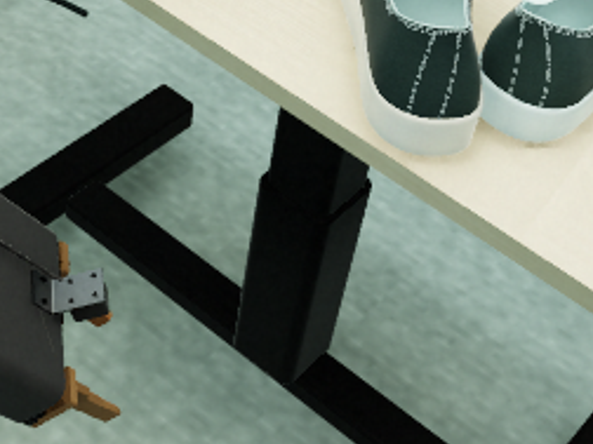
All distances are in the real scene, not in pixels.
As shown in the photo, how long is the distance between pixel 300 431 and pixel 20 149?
1.986 feet

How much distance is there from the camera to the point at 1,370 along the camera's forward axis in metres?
0.71

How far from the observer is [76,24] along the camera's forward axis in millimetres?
1956

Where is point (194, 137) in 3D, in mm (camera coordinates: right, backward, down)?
(-156, -1818, -129)

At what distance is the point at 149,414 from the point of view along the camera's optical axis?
4.872 ft

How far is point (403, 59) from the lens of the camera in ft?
2.22

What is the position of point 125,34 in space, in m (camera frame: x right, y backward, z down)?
(-0.280, -1.957, -0.309)

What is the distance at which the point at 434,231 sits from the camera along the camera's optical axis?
5.758 feet

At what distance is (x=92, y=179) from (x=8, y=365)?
3.035ft

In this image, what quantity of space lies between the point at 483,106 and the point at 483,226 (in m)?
0.09

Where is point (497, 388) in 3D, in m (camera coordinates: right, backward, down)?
(0.262, -1.584, 0.217)

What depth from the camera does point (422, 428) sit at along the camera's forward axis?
4.603 ft

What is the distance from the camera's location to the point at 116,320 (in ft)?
5.16

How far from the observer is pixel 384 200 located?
1.78m

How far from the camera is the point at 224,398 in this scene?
151.6 centimetres

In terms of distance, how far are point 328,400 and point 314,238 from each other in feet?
0.88
